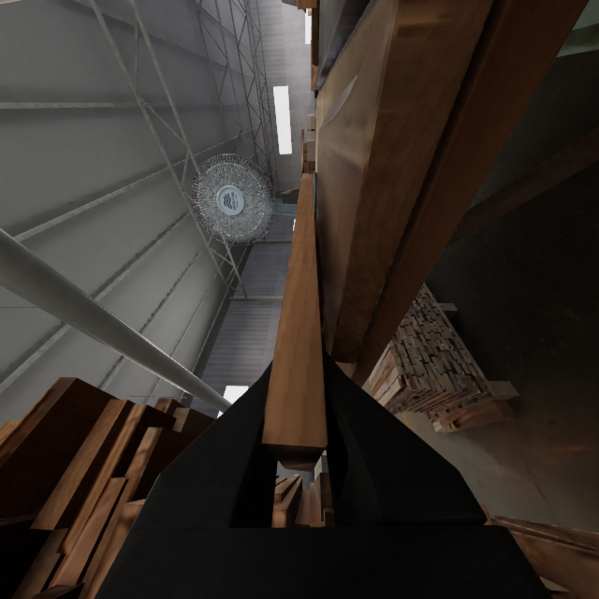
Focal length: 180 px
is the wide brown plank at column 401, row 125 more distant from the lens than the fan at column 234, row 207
no
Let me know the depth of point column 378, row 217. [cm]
~7.6 cm
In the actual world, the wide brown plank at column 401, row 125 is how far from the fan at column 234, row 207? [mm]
~797 mm
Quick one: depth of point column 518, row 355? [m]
~0.797 m
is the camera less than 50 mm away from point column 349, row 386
no
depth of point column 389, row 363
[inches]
~37.8 in
